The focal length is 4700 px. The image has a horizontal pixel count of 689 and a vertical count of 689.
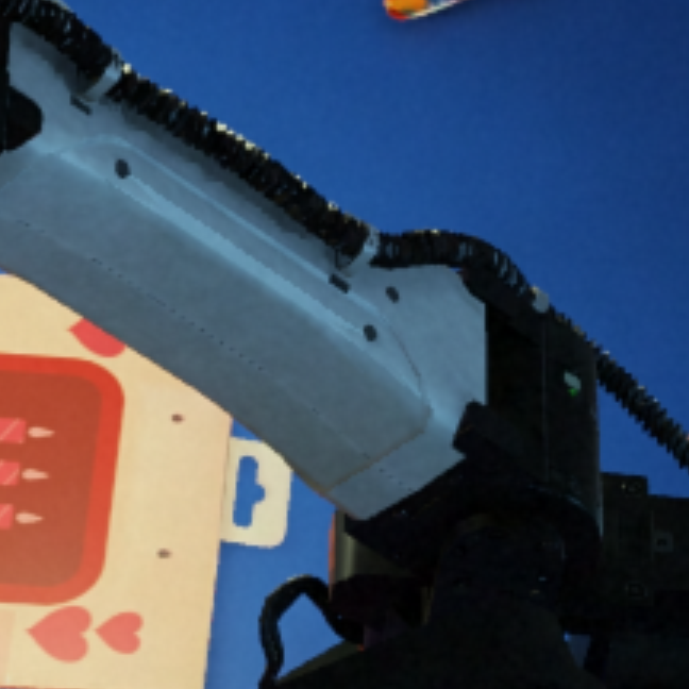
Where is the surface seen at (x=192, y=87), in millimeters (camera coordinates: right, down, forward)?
(-59, -100, 1833)

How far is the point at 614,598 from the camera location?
4.461 ft

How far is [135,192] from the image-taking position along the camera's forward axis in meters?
1.234

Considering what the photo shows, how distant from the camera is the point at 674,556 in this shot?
1373mm

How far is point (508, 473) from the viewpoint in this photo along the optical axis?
4.275 ft

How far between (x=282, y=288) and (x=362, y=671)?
137 mm

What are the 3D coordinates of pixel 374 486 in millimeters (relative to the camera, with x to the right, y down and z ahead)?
(8, 39, 1307)

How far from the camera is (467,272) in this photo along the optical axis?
1326 mm

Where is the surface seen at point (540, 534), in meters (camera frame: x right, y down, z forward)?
(0.055, 0.053, 1.312)

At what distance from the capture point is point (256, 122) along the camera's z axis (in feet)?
5.979

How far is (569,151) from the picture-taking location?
1.824 metres

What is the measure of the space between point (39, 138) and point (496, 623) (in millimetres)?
174

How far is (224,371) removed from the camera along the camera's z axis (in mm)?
1284

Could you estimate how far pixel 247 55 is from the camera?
1.846 metres

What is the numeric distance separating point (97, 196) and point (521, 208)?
0.588 meters

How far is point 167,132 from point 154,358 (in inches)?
2.64
